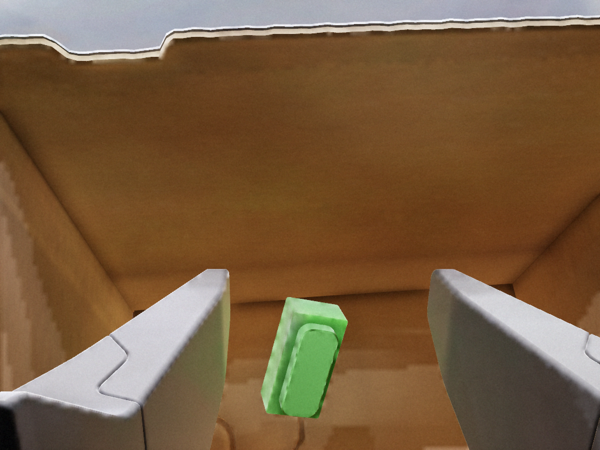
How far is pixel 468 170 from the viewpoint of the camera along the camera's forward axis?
0.183 meters

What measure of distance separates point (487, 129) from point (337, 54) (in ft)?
0.181

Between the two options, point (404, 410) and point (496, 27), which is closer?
point (496, 27)

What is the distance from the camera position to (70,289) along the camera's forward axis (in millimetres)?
184

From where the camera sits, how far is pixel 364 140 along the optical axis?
6.49 inches

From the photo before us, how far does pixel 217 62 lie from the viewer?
0.133m

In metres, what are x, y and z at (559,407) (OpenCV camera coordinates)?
(0.031, 0.022, 0.069)

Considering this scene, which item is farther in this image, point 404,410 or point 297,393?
point 404,410

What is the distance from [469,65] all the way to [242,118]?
0.058 m

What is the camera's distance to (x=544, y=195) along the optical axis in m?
0.201

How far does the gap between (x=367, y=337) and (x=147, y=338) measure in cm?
19.7

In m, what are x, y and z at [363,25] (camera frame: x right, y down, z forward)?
(0.014, -0.044, 0.129)

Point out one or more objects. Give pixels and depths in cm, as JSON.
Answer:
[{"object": "green toy brick", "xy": [314, 327], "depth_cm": 15.6}]

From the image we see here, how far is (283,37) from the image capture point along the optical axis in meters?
0.128

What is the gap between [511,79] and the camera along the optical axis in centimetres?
14.6

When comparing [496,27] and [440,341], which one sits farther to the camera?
[496,27]

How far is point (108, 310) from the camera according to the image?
0.226 m

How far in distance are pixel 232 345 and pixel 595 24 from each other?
0.188 meters
